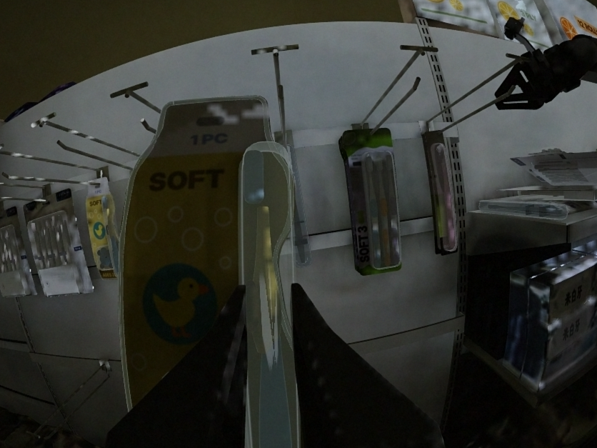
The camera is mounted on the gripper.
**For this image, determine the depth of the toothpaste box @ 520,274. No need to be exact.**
around 40 centimetres

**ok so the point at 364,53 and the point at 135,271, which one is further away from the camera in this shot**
the point at 364,53

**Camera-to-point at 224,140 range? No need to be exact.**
around 13 centimetres

